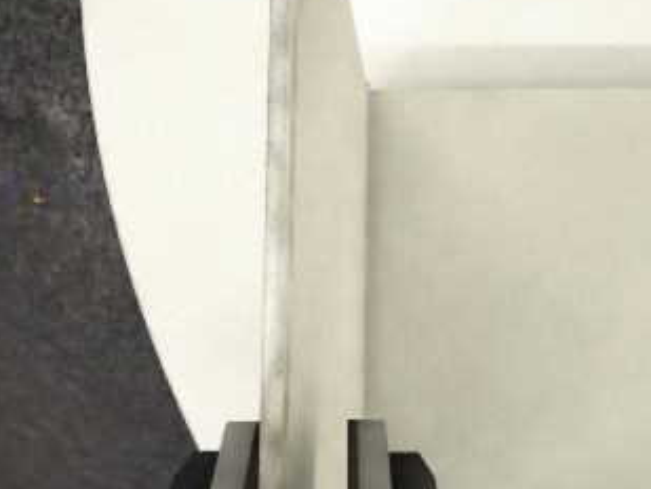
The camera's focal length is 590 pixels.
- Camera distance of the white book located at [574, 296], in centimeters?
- About 24.7 centimeters
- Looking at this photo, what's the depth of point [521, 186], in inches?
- About 9.8 inches
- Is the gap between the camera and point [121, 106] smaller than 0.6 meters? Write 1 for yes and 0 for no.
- 1
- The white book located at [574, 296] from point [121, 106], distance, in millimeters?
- About 243 millimeters
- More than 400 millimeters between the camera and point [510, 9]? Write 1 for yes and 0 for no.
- 0
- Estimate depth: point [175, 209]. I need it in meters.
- About 0.308 meters
